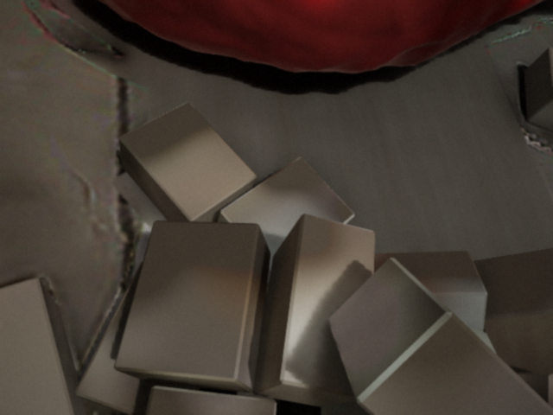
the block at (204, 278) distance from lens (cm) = 9.9
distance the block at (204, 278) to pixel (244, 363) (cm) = 2.0
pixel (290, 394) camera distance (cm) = 9.3
